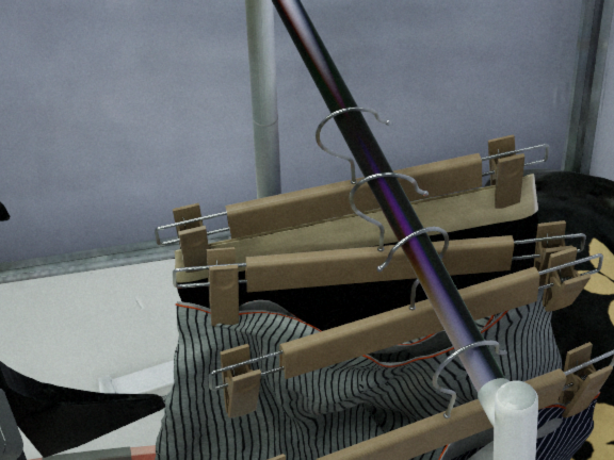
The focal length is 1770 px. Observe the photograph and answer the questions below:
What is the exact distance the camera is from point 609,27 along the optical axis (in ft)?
5.727

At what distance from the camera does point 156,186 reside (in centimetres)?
184.8

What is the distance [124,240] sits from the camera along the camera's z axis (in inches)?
74.97

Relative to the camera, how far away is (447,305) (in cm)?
109.4

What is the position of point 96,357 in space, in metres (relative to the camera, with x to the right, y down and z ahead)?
(-0.208, 0.126, 1.756)

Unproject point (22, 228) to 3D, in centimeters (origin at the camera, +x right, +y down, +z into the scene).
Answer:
(-29.9, -0.2, 186.6)

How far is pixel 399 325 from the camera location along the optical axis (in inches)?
46.72

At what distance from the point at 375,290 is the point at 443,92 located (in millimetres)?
490

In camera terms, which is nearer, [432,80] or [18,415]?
[18,415]

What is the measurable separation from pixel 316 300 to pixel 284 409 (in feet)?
0.298

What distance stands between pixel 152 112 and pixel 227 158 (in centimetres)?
10.7

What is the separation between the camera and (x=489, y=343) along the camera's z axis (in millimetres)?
1075

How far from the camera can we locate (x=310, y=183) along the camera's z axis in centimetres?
188.0

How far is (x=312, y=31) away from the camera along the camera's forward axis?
4.143 feet

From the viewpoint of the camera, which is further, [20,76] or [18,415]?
[20,76]

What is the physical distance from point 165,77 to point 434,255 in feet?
2.188

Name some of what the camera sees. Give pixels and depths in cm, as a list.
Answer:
- wooden hanger (420, 431): 111.5 cm
- clothes rack (311, 51): 124.9 cm

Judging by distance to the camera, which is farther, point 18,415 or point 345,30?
point 345,30
